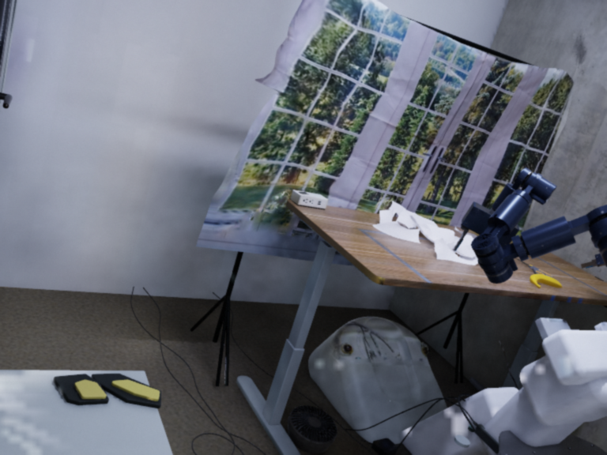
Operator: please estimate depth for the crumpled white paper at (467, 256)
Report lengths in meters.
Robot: I'd estimate 2.43 m.
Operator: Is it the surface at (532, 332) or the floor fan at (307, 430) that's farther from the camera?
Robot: That's the surface at (532, 332).
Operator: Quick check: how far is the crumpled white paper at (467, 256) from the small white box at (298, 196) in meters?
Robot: About 0.72 m, straight-line.
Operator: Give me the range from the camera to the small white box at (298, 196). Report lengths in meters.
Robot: 2.45 m, roughly.
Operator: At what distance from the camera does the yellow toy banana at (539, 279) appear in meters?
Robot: Depth: 2.41 m.
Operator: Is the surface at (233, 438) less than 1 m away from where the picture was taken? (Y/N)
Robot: N.
